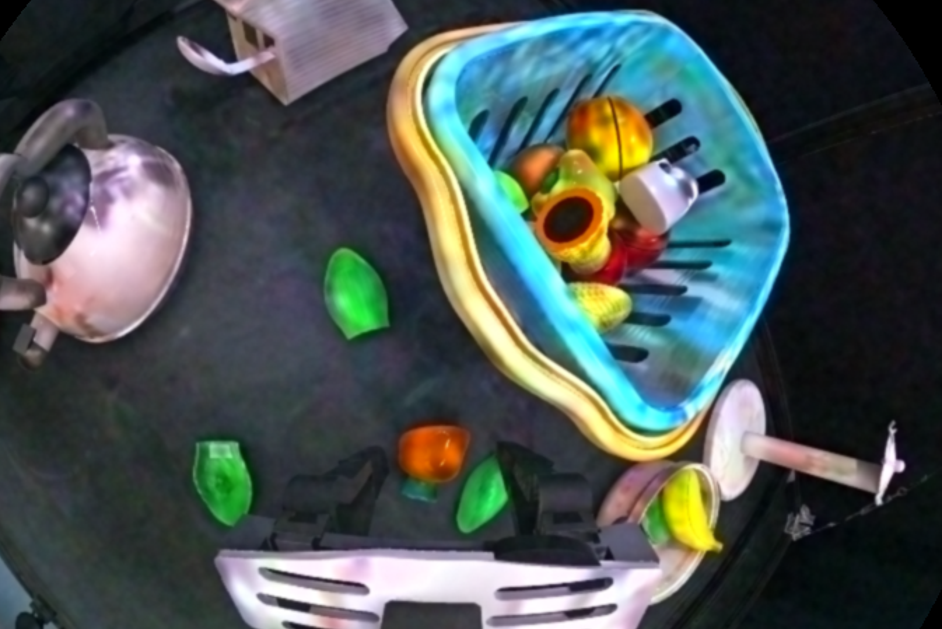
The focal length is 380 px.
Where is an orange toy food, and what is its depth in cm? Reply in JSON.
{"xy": [436, 455], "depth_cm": 19.6}
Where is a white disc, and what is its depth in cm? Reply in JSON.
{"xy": [728, 440], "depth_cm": 31.2}
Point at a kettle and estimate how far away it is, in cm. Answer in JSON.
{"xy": [136, 280], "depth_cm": 14.0}
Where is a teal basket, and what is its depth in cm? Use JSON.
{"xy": [518, 320], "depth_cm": 13.2}
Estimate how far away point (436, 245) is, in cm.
10.7
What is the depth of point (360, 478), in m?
0.16
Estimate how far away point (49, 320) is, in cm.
11.3
